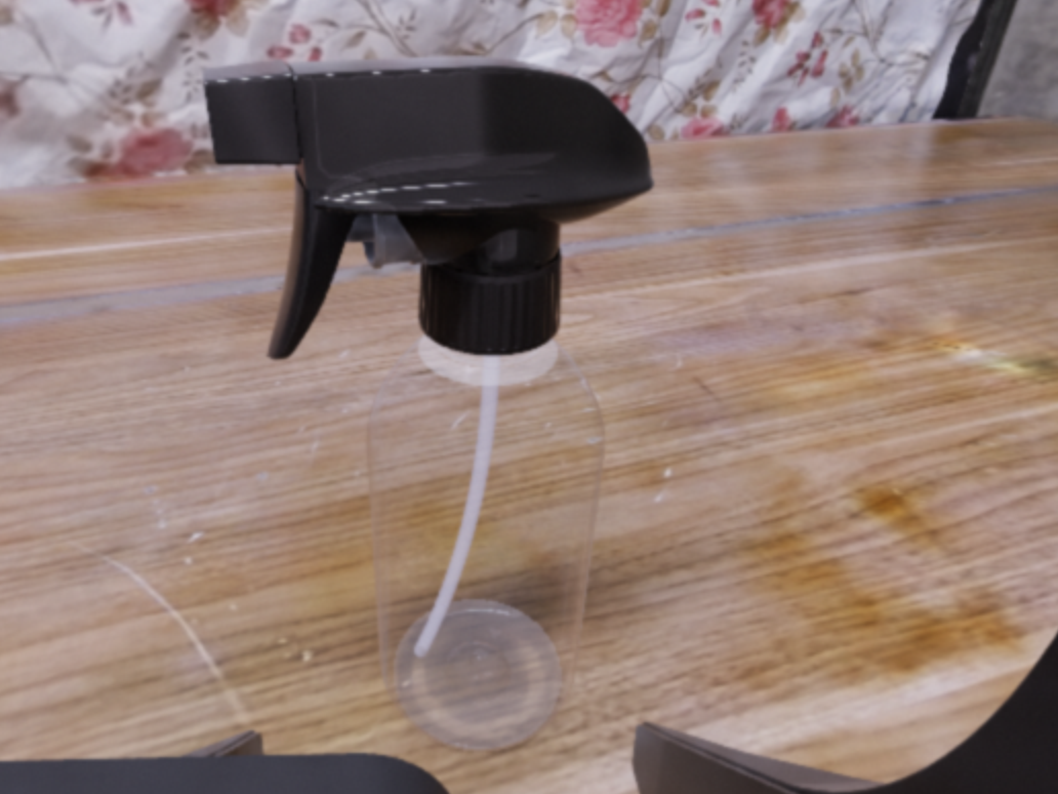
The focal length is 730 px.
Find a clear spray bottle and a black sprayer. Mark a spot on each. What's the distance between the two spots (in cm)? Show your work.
Clear spray bottle: at (497, 511), depth ≈ 15.8 cm
Black sprayer: at (489, 280), depth ≈ 14.7 cm
Gap across the image ≈ 5.0 cm
Depth gap = 15.8 − 14.7 = 1.1 cm
Total distance = √(gap across the image² + depth gap²) = √(5.0² + 1.1²) = 5.1 cm
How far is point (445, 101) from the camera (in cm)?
13.4
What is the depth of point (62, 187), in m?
0.657
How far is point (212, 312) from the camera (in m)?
0.444
